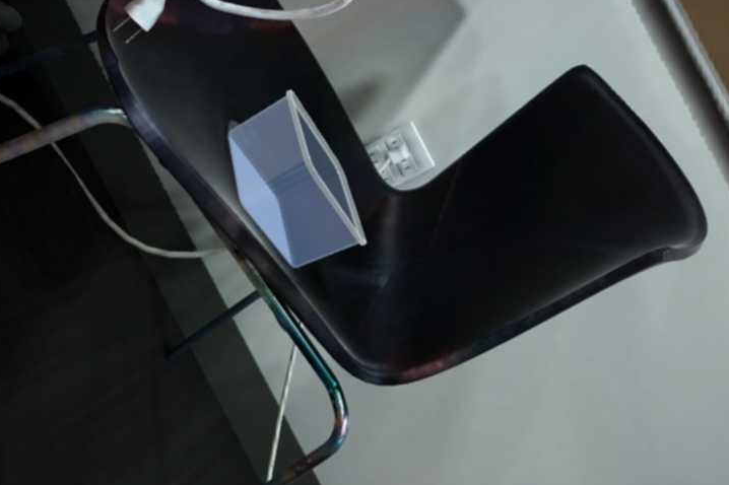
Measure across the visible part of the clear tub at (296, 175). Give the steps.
Real size ≈ 15.9 cm
Edge pixels: (248, 119), (335, 252)
Apparent size = √((335 - 248)² + (252 - 119)²) = 159 px
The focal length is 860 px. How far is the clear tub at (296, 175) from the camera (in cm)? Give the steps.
Distance from the camera = focal length × real size / apparent size = 860 × 15.9 / 159 = 86.0 cm
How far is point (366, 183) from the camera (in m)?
1.12
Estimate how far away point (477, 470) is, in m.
1.34
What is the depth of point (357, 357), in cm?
81.2
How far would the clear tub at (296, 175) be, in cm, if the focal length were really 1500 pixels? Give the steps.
Distance from the camera = focal length × real size / apparent size = 1500 × 15.9 / 159 = 150.0 cm
